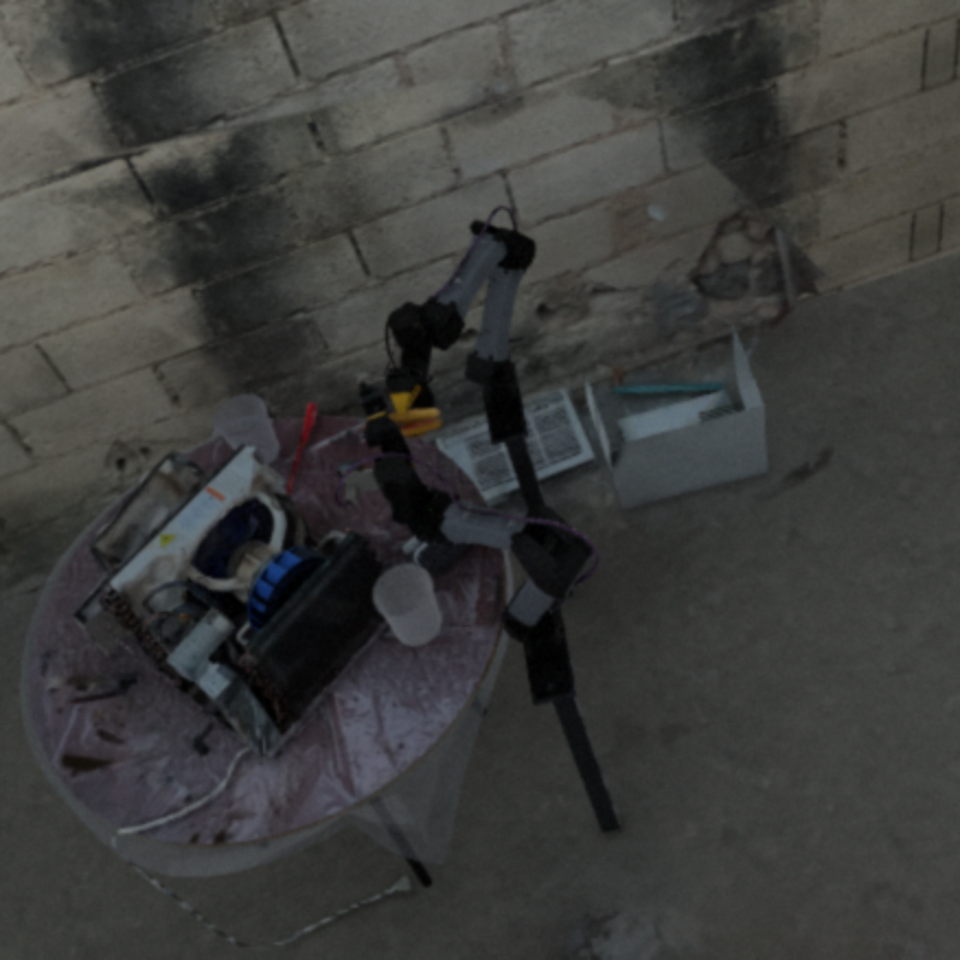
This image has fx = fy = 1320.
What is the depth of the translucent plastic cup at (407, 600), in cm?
249.7
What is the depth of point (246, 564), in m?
2.409
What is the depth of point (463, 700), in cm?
239.4
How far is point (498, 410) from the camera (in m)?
2.811
